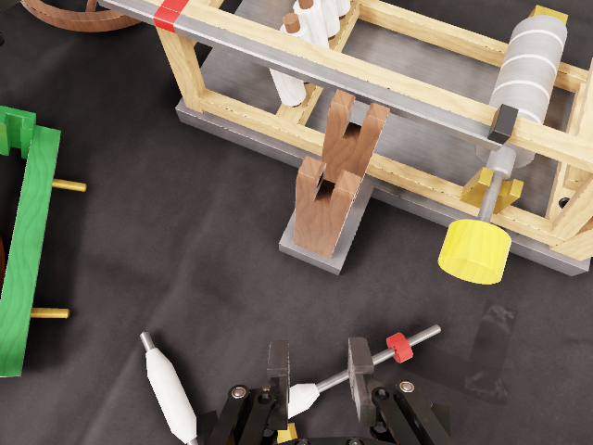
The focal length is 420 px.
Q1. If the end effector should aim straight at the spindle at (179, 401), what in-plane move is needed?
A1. 6.8 cm left; 4.1 cm down

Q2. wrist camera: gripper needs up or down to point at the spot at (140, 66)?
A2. up

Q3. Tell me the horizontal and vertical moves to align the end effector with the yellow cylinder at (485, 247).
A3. 7.3 cm right; 4.1 cm up

